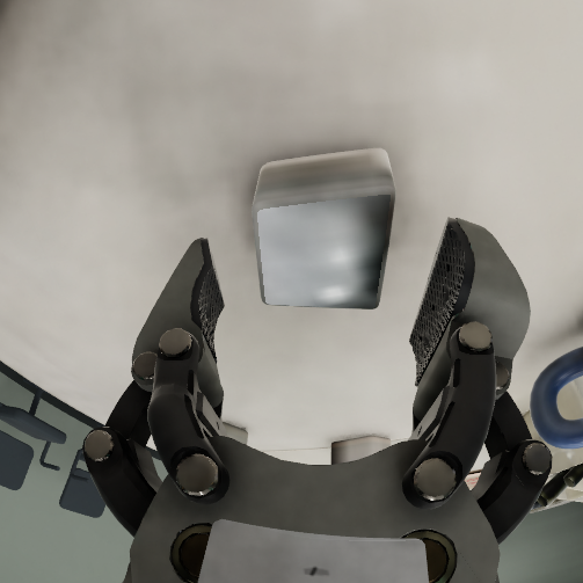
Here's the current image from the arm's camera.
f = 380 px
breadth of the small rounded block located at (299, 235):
4.1 centimetres
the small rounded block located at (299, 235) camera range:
11.6 centimetres
